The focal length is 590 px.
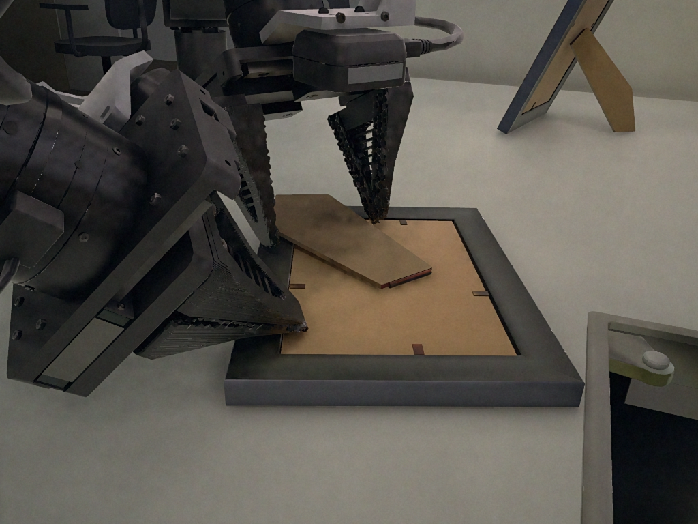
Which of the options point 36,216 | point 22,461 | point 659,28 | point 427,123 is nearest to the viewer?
point 36,216

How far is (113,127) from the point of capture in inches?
8.07

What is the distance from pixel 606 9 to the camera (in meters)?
0.671

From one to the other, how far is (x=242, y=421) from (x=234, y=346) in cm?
3.4

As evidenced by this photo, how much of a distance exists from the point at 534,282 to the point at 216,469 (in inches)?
8.32

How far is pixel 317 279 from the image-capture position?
312 millimetres

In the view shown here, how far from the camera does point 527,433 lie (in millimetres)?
228

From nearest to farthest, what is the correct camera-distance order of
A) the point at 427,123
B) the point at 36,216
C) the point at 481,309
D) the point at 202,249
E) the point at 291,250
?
1. the point at 36,216
2. the point at 202,249
3. the point at 481,309
4. the point at 291,250
5. the point at 427,123

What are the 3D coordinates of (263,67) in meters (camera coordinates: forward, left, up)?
(0.305, 0.044, 0.100)

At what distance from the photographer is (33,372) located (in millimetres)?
191

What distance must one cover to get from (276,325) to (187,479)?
0.067 metres

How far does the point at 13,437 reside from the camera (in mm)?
219

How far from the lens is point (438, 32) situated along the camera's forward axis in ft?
3.068

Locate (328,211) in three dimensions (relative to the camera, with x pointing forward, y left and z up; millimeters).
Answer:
(380, 13, 32)

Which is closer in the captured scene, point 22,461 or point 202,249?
point 202,249

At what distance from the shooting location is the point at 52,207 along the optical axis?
0.161m

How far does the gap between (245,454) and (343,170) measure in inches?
13.48

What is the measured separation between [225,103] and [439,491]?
210mm

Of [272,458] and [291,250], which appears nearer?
[272,458]

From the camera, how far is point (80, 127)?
17.2 cm

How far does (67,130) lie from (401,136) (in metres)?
0.219

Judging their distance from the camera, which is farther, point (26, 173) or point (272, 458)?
point (272, 458)

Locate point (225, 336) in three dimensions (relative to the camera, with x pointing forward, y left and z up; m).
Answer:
(0.223, 0.046, -0.028)
